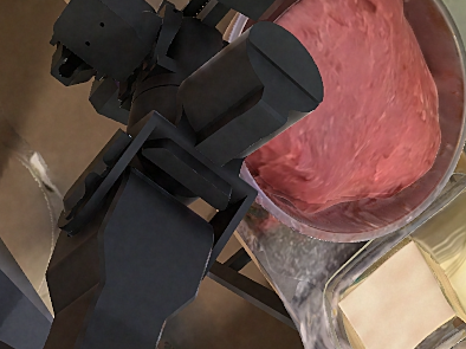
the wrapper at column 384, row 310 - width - 3.6 inches
